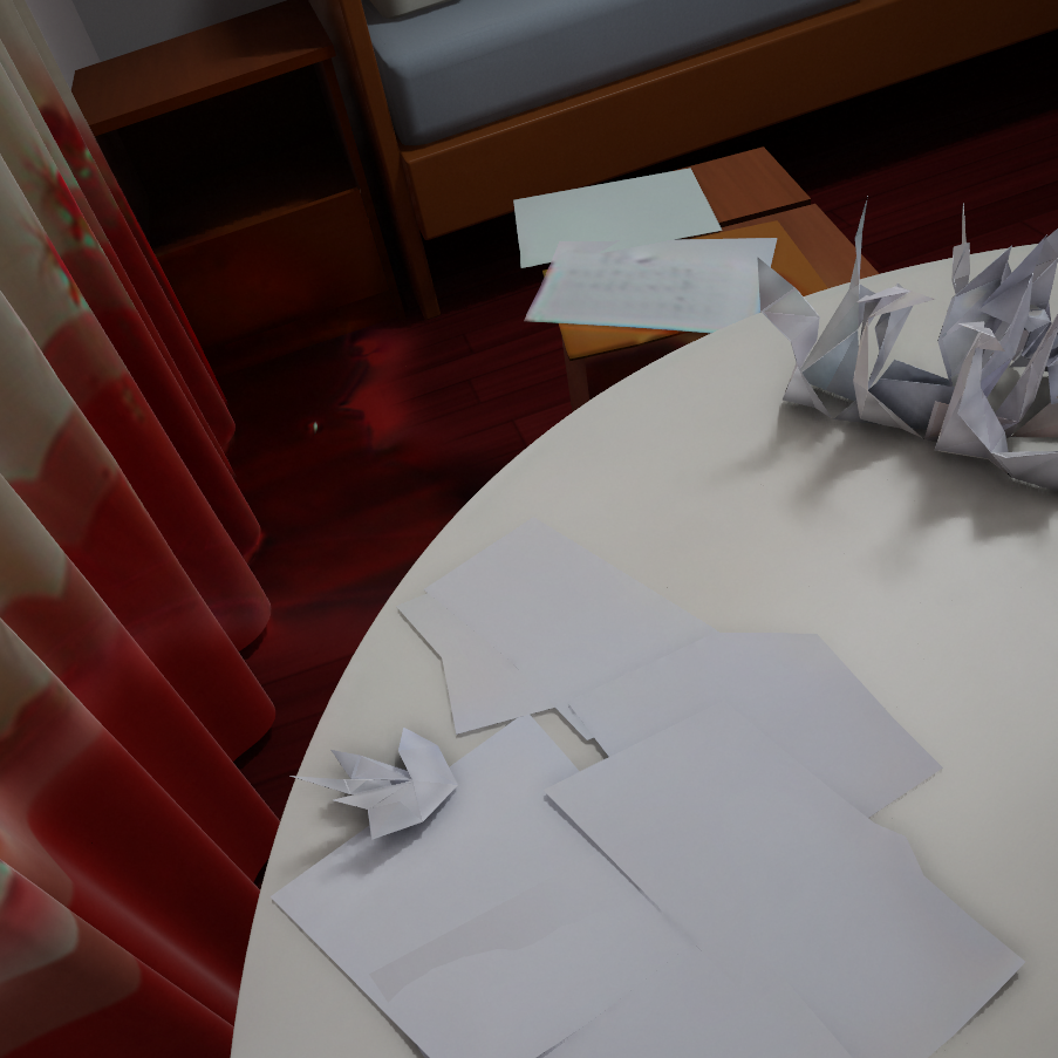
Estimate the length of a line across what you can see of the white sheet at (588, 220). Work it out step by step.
Physical size ~ 26.9 cm
Opposite edges: (517, 234), (706, 198)
Size in pixels = sqrt((706 - 517)**2 + (234 - 198)**2) = 192 px
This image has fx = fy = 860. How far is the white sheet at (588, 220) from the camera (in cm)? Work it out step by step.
Distance from the camera = focal length * physical size / size in pixels = 860 * 26.9 / 192 = 120.5 cm
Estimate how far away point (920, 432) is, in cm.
43.4
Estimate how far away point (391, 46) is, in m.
1.70
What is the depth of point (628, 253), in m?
1.17
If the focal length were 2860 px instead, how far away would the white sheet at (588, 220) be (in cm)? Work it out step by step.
Distance from the camera = focal length * physical size / size in pixels = 2860 * 26.9 / 192 = 400.7 cm
